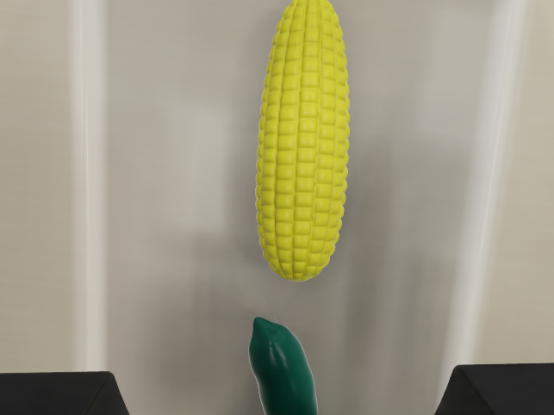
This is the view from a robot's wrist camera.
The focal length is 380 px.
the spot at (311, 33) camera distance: 11.8 cm
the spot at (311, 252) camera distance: 12.2 cm
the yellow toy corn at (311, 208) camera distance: 11.9 cm
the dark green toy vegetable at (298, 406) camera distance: 13.3 cm
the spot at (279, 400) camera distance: 13.2 cm
